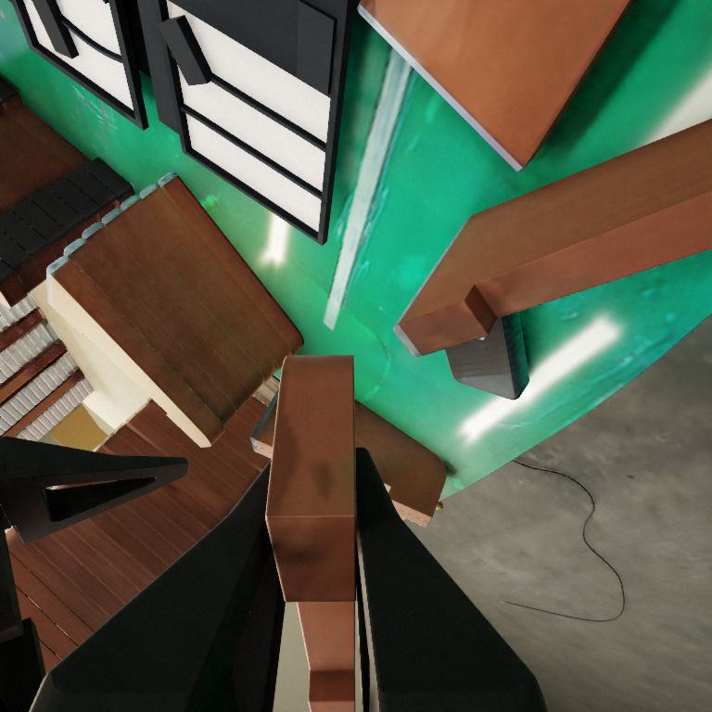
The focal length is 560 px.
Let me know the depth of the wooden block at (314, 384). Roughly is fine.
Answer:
11cm
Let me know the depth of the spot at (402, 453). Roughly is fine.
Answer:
44cm
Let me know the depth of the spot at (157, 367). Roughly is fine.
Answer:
37cm
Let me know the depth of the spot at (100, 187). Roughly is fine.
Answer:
43cm
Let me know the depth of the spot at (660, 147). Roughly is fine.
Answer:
17cm
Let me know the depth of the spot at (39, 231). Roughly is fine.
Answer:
40cm
